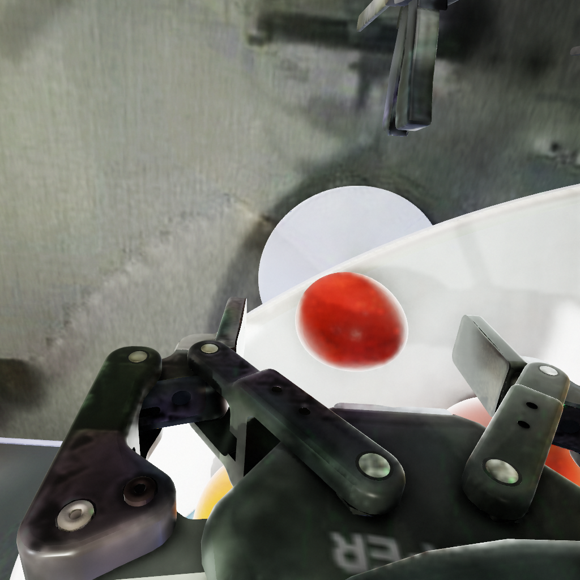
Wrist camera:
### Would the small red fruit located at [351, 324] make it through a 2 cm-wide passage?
no

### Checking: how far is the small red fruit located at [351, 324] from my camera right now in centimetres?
roughly 15.5 cm

